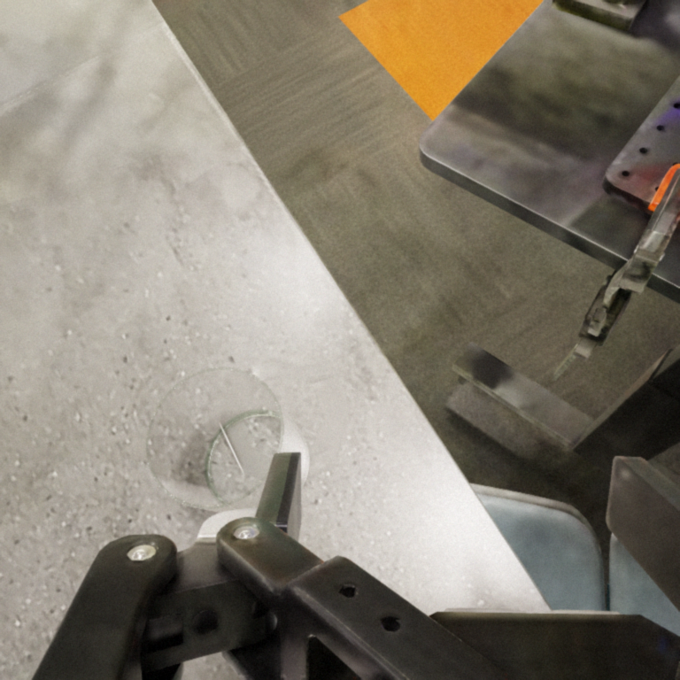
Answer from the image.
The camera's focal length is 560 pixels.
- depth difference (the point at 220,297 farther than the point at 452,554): 9.9 cm
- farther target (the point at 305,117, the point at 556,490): the point at 305,117
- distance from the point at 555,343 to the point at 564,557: 82.8 cm
